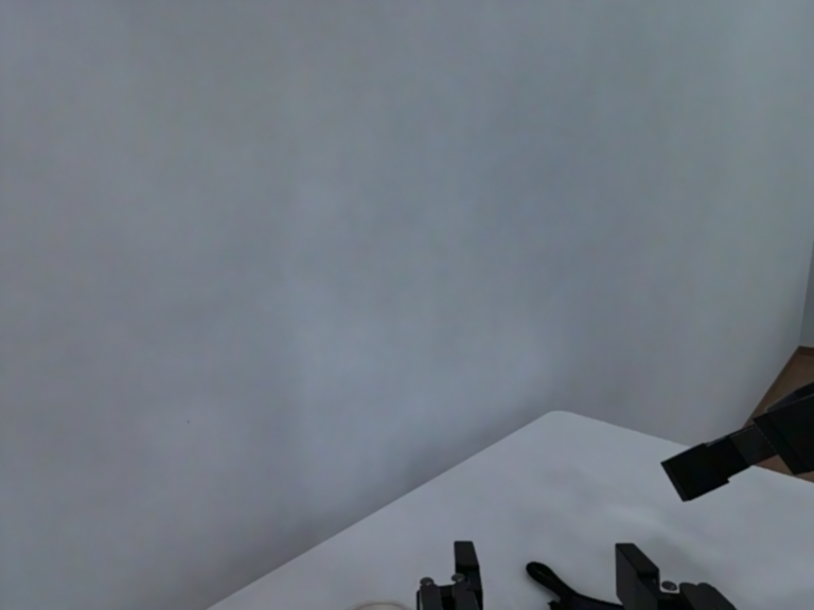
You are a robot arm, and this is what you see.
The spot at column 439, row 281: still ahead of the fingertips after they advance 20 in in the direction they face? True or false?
False.
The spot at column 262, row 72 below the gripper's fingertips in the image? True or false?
False.
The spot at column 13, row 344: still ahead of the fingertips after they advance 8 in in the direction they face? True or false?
False.
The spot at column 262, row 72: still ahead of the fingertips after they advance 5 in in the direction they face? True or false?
True.
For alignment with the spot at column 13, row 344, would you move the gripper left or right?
From what I can see, left.
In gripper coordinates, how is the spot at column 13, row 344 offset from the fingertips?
Move the gripper 294 mm to the left, 79 mm up and 101 mm forward.
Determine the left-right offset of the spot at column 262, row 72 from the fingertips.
Close to 173 mm to the left.
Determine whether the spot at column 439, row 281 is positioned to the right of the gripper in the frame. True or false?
False.
